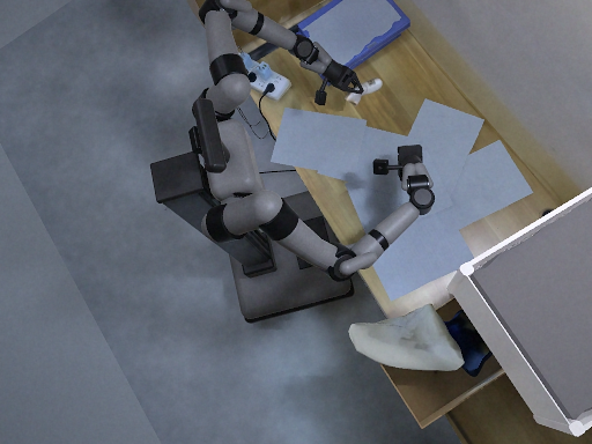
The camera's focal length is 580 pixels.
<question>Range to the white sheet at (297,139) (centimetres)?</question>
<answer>202 centimeters</answer>
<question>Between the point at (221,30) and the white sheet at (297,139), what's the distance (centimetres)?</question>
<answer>62 centimeters</answer>
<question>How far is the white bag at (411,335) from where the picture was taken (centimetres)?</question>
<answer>163 centimeters</answer>
